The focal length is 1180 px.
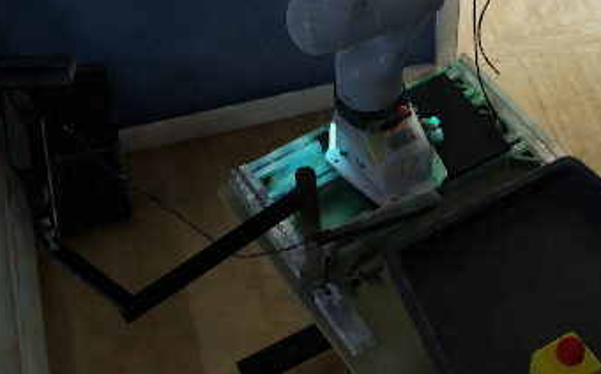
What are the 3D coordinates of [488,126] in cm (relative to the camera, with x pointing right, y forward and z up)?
(33.0, 211.9, 10.6)

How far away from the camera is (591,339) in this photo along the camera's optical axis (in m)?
1.72

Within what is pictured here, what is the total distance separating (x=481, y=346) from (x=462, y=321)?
4.9cm

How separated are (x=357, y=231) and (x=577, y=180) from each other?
0.35 m

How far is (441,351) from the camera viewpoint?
171.4cm

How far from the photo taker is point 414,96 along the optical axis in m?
2.17

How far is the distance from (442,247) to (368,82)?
298 mm

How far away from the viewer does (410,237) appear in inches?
71.06

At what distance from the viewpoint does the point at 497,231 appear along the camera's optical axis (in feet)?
6.02

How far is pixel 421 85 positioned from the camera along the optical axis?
7.168 ft

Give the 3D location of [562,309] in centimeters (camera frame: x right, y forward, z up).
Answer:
(38.2, 174.7, -18.0)

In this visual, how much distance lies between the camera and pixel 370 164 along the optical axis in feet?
6.60

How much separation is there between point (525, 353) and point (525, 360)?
1.1 centimetres

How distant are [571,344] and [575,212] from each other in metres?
0.30

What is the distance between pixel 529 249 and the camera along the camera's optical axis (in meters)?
1.81

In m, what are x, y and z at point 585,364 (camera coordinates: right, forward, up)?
(0.388, 1.631, -0.243)

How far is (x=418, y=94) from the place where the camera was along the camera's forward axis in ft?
7.13
